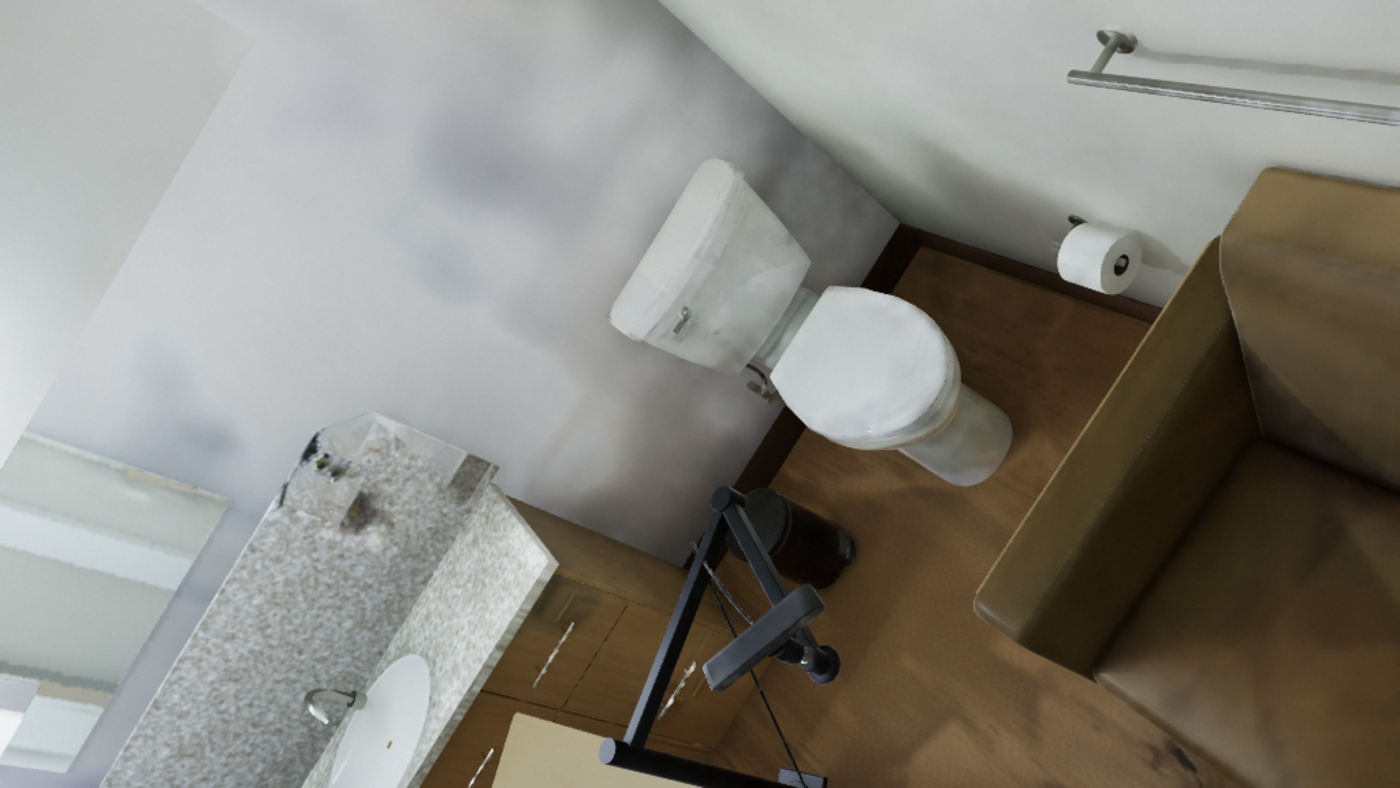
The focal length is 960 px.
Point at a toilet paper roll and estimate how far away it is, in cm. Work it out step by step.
Pixel: (1095, 249)
Edges: (1061, 244), (1138, 270)
Apparent size = √((1138 - 1061)² + (270 - 244)²) = 81 px
Physical size ≈ 15.6 cm
Distance = focal length · physical size / apparent size = 960 · 15.6 / 81 = 184.9 cm
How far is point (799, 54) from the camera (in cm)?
200.1
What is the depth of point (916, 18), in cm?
152.6
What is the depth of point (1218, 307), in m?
1.44
